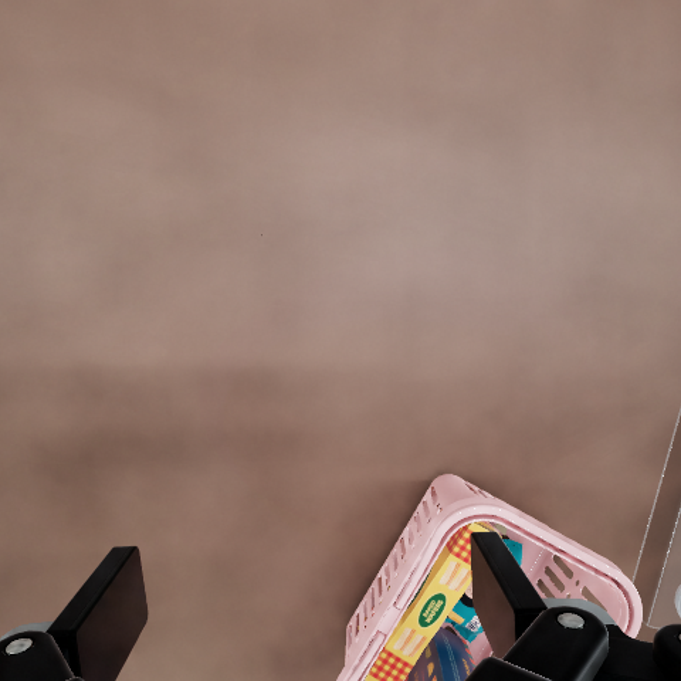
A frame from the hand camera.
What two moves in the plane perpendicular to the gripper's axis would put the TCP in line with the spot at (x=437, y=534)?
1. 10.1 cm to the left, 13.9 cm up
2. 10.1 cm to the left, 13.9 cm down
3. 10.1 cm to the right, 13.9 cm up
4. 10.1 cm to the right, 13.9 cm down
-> 4
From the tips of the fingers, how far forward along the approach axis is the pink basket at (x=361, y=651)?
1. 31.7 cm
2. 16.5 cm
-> 1
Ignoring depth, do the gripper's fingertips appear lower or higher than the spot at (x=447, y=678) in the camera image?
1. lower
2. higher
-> 2
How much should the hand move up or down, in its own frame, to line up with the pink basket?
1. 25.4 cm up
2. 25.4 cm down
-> 2
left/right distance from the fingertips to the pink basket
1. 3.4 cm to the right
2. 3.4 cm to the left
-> 1
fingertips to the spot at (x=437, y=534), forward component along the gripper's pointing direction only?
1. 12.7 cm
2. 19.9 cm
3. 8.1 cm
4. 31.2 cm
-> 4
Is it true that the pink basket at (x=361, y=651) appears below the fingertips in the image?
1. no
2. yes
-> 2
